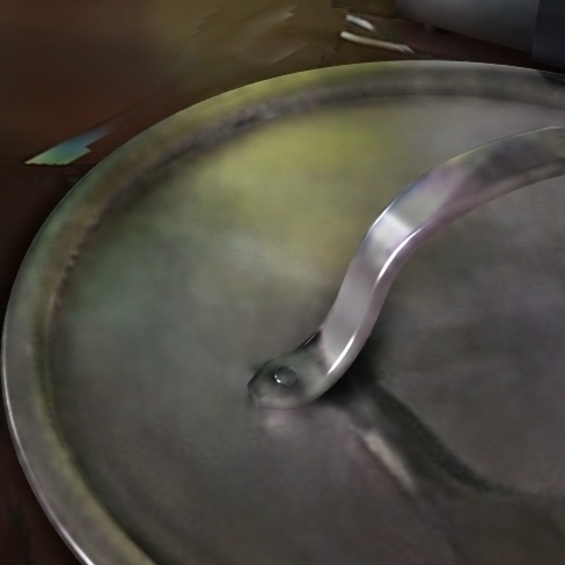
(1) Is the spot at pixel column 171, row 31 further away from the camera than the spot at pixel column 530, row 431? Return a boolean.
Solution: True
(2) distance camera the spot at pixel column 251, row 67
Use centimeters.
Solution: About 41.0 centimeters.
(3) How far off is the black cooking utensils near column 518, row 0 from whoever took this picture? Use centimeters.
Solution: About 40.7 centimeters.
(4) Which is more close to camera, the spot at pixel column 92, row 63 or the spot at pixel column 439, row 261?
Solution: The spot at pixel column 439, row 261.
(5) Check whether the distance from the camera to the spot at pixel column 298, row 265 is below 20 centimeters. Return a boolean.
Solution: False
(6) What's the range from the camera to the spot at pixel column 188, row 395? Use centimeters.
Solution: About 31.7 centimeters.
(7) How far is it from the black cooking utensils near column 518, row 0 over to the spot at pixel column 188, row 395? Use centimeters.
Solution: About 14.8 centimeters.
